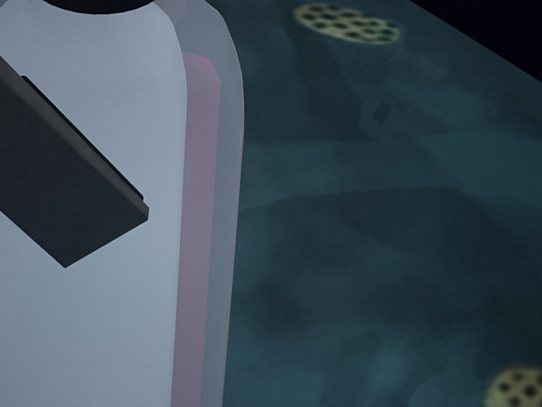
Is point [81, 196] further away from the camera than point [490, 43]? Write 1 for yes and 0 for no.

0

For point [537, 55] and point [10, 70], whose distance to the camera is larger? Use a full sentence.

Seen from the camera, of point [537, 55] and point [10, 70] the further one is point [537, 55].

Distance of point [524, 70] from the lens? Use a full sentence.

Judging by eye, point [524, 70] is 1005 mm from the camera.

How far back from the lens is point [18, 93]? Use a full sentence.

The depth at point [18, 93] is 434 mm.

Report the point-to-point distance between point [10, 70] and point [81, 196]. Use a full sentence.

Measured in 3D, the distance from point [10, 70] to point [81, 196] is 33 mm.

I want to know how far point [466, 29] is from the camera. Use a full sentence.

Point [466, 29] is at a depth of 972 mm.

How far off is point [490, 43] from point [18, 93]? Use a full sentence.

The vector from point [18, 93] to point [490, 43] has a length of 574 mm.

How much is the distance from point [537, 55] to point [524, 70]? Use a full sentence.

The distance separating point [537, 55] and point [524, 70] is roughly 10 mm.

